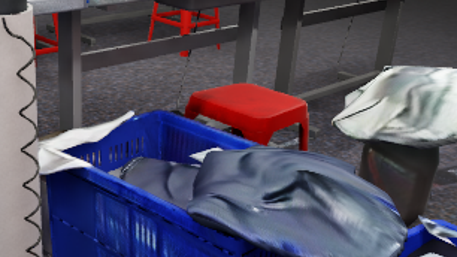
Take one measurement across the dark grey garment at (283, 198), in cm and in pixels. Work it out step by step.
Actual size ≈ 48.3 cm
Edge pixels: (198, 170), (407, 239)
Size in the image = sqrt((407 - 198)^2 + (239 - 170)^2) = 220 px
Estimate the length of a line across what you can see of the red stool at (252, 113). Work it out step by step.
Actual size ≈ 38.1 cm
Edge pixels: (191, 94), (308, 130)
Size in the image = sqrt((308 - 191)^2 + (130 - 94)^2) = 122 px
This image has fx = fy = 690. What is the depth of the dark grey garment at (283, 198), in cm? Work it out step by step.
Distance = focal length * actual size / size in the image = 690 * 48.3 / 220 = 151.5 cm
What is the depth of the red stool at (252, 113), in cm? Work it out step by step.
Distance = focal length * actual size / size in the image = 690 * 38.1 / 122 = 215.5 cm
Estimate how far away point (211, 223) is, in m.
1.422
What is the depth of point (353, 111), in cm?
213.9
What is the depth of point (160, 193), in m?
1.874
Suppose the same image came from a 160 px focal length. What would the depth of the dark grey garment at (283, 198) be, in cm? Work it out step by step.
Distance = focal length * actual size / size in the image = 160 * 48.3 / 220 = 35.1 cm
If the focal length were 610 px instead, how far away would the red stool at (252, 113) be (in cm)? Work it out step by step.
Distance = focal length * actual size / size in the image = 610 * 38.1 / 122 = 190.5 cm
